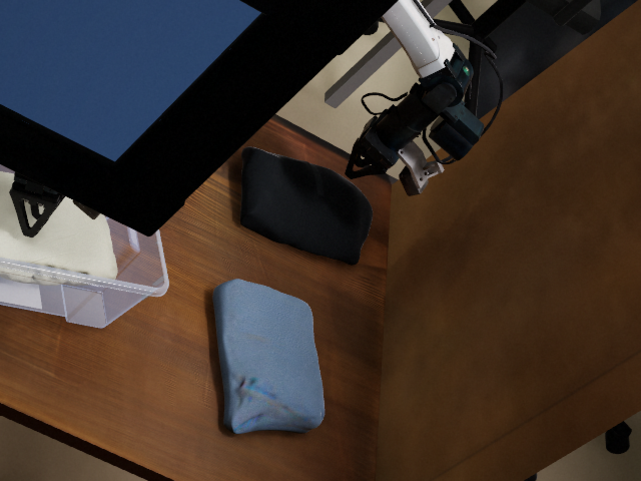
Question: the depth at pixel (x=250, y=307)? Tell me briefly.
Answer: Estimated at 3.11 m.

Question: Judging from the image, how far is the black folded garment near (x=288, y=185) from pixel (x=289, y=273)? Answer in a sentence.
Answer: That's roughly 0.15 m.

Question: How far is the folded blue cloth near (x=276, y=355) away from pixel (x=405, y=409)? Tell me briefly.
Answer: Approximately 0.23 m.

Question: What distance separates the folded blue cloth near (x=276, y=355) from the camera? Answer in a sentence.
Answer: The camera is 3.09 m from the folded blue cloth near (x=276, y=355).

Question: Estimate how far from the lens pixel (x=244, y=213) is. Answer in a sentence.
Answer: I'd estimate 3.25 m.

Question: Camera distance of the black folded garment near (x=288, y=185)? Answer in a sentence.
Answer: The depth is 3.32 m.

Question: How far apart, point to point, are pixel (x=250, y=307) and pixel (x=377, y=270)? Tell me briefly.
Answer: 0.37 m or so.

